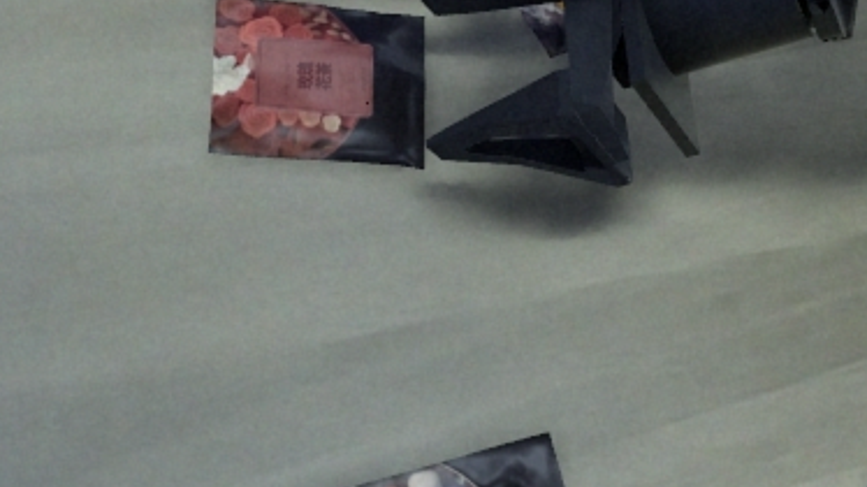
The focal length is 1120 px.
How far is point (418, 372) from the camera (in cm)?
44.6
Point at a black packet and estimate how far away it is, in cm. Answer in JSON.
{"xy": [283, 98], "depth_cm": 48.2}
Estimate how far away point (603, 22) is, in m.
0.412
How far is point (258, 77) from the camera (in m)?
0.486
